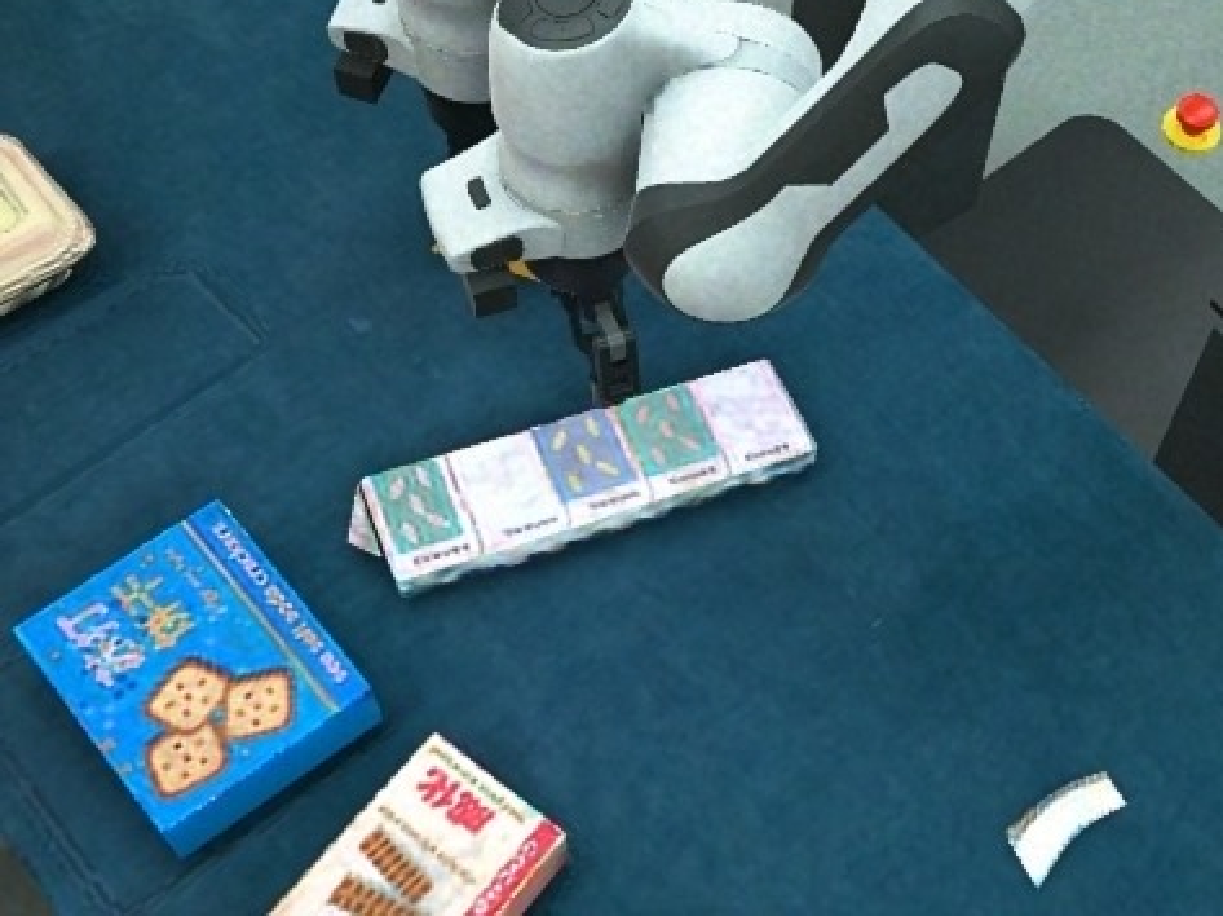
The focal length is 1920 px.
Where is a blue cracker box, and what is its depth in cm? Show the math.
Pixel: (210, 655)
Endpoints: (121, 559), (282, 788)
Apparent size = √((282 − 121)² + (788 − 559)²) = 280 px
Real size ≈ 17.5 cm
Distance from the camera = focal length × real size ÷ apparent size = 1920 × 17.5 ÷ 280 = 120.0 cm
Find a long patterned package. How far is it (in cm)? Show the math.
Pixel: (709, 425)
Endpoints: (380, 539), (798, 411)
Apparent size = √((798 − 380)² + (539 − 411)²) = 437 px
Real size ≈ 28.8 cm
Distance from the camera = focal length × real size ÷ apparent size = 1920 × 28.8 ÷ 437 = 126.5 cm
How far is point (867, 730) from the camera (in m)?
1.224
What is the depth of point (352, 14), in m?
1.184
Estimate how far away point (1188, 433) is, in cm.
151.3
